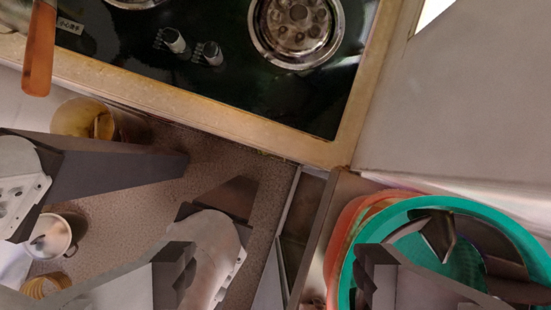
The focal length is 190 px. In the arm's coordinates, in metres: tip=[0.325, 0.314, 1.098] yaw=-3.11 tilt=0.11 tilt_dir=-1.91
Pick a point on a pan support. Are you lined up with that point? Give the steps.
Pan support: at (497, 279)
Spot straight below the gripper: (266, 167)
Gap right in the image ≈ 0.327 m
Gap up in the image ≈ -0.120 m
Image right, in the arm's axes = (cos(yaw), sin(yaw)) = (cos(-3.11), sin(-3.11)) = (-1.000, -0.032)
Image up, in the arm's axes = (-sin(yaw), cos(yaw)) = (0.032, -1.000)
Move = gap right · image right + gap up · image up = 0.327 · (-1.000, -0.032) + (-0.120) · (0.032, -1.000) = (-0.331, 0.110) m
Target = tip + move = (0.325, 0.314) + (-0.331, 0.110) = (-0.006, 0.424) m
Length of the move = √((-0.331)² + 0.110²) = 0.349 m
Lined up (within 0.02 m)? 0.349 ≥ 0.02, so no
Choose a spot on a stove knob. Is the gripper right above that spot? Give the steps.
Stove knob: at (211, 51)
Spot straight below the gripper: (266, 167)
Gap right in the image ≈ -0.125 m
Gap up in the image ≈ 0.275 m
Image right, in the arm's axes = (cos(yaw), sin(yaw)) = (cos(-3.11), sin(-3.11)) = (-1.000, -0.032)
Image up, in the arm's axes = (-sin(yaw), cos(yaw)) = (0.032, -1.000)
Move = gap right · image right + gap up · image up = -0.125 · (-1.000, -0.032) + 0.275 · (0.032, -1.000) = (0.134, -0.271) m
Target = tip + move = (0.325, 0.314) + (0.134, -0.271) = (0.459, 0.043) m
Length of the move = √(0.134² + (-0.271)²) = 0.302 m
Lined up (within 0.02 m)? 0.302 ≥ 0.02, so no
